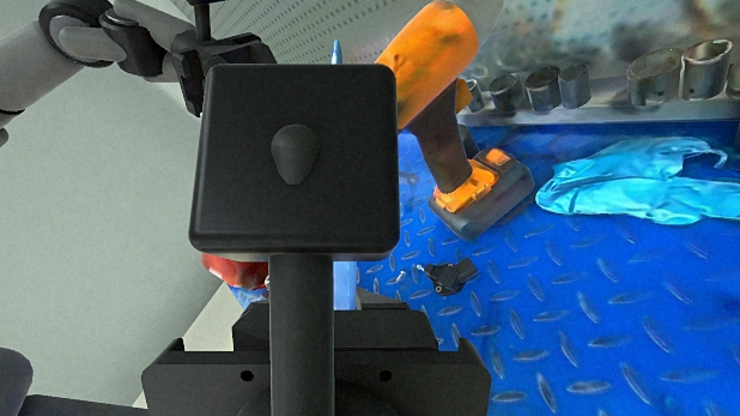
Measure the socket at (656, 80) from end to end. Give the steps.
Real span ≈ 5.0 cm
Edge pixels: (656, 50), (656, 104)
Span in the image = 104 - 50 = 54 px
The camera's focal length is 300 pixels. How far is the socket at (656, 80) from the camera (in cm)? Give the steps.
Distance from the camera = focal length × real span / span in the image = 300 × 5.0 / 54 = 27.8 cm
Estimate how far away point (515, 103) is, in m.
0.386
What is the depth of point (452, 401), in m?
0.088
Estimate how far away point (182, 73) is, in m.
0.290
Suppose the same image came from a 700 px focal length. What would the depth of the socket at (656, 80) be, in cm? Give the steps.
Distance from the camera = focal length × real span / span in the image = 700 × 5.0 / 54 = 64.8 cm
